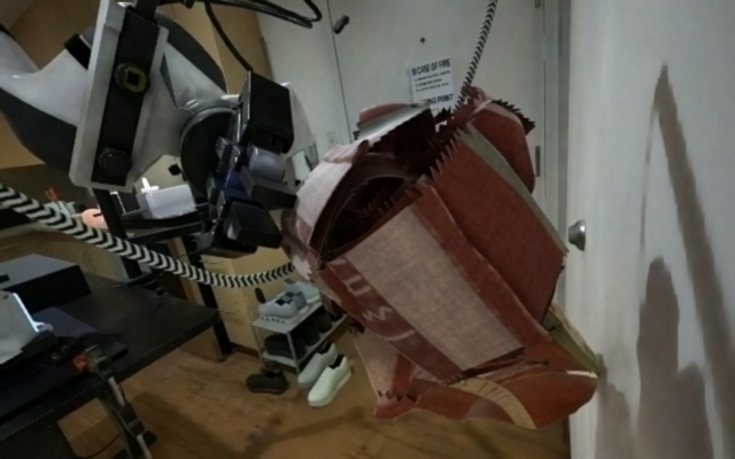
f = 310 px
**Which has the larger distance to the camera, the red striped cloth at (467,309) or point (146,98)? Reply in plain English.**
It would be point (146,98).

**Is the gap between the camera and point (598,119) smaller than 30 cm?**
no

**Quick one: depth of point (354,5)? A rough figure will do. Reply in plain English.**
Estimated at 148 cm.

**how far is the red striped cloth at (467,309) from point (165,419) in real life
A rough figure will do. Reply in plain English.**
I'd say 194 cm.

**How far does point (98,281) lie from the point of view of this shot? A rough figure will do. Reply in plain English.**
About 95 cm from the camera.

